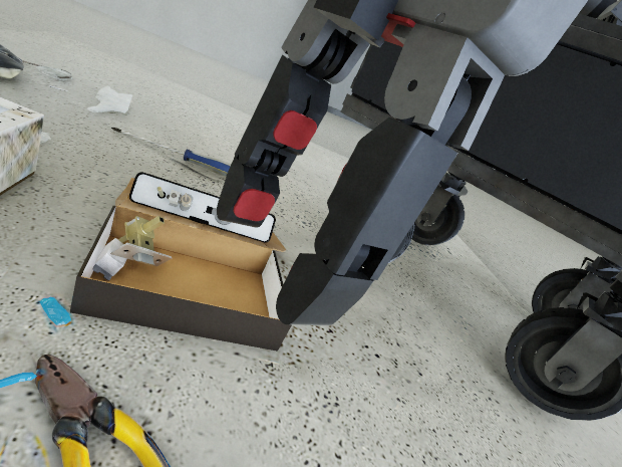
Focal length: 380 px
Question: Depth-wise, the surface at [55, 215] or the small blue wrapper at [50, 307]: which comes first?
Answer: small blue wrapper at [50, 307]

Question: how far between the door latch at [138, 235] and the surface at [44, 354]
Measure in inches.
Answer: 5.8

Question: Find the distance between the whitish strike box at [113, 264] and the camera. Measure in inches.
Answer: 14.7

